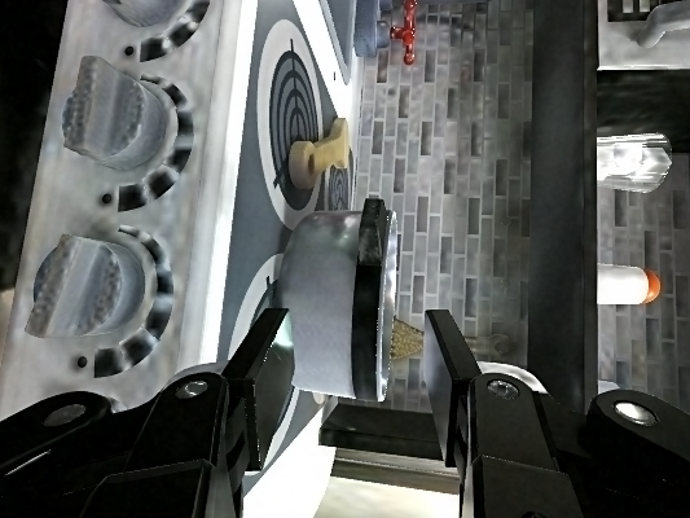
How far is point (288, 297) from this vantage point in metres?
0.19

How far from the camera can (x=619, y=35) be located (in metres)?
0.27

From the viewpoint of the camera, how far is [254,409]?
72 millimetres

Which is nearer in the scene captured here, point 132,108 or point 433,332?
point 433,332

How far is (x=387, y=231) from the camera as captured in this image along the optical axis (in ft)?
0.64

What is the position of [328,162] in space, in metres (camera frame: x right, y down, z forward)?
(-0.011, -0.068, 0.254)

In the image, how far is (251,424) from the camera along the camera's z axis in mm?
73

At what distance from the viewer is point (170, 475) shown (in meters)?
0.04

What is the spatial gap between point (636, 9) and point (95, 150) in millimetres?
381

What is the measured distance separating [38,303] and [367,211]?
0.449ft

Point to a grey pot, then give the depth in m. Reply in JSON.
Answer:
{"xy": [333, 328], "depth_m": 0.183}

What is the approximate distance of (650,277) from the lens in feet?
0.87

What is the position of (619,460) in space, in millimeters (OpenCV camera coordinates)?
(42, 31, 53)

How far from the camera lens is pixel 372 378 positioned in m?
0.19

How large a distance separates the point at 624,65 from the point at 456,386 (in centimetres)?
32.5

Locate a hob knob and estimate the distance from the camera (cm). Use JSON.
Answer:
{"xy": [109, 273], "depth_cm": 14.9}

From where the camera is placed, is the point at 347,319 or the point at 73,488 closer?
the point at 73,488

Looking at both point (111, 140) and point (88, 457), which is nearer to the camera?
point (88, 457)

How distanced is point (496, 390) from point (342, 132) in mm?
267

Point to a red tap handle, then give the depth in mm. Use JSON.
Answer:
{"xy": [395, 31], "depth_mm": 373}
